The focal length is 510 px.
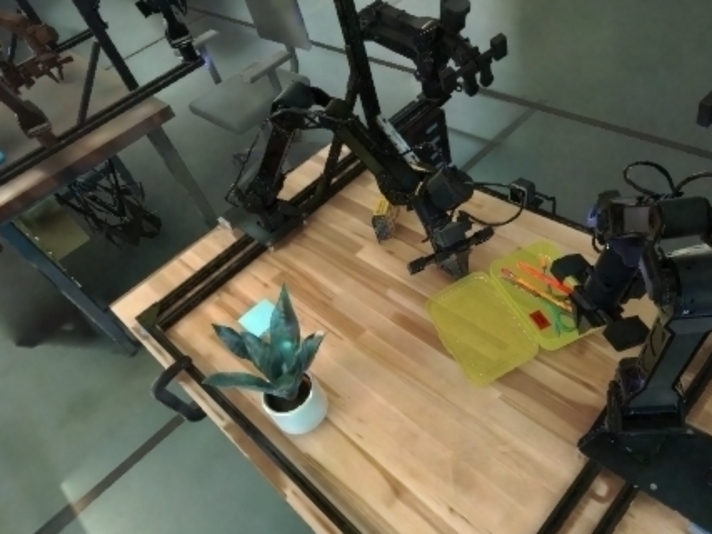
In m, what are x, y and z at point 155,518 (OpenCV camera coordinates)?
(-0.680, 0.861, 1.743)

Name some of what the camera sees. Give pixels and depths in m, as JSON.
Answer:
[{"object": "potted plant", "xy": [294, 387], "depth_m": 0.847}, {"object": "chair", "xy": [224, 109], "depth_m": 2.563}]

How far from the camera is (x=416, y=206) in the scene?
3.382 feet

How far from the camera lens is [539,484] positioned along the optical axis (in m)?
0.724

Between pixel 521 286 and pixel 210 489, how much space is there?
136.2 centimetres

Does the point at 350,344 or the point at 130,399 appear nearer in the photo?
the point at 350,344

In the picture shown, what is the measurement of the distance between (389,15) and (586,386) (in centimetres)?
108.5

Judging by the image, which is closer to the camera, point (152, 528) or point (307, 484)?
point (307, 484)

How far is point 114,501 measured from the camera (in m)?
1.832

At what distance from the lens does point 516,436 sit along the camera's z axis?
30.90 inches

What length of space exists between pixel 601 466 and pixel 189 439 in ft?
5.286

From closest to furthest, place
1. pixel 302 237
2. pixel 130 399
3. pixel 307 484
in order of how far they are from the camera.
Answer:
pixel 307 484 < pixel 302 237 < pixel 130 399

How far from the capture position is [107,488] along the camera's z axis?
6.157ft

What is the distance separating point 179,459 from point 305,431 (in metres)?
1.214

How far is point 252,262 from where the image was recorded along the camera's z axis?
4.091 feet

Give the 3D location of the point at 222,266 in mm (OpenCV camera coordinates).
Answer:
(-316, 2, 1267)

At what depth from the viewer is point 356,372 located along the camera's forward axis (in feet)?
3.123

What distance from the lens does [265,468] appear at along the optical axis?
867 millimetres
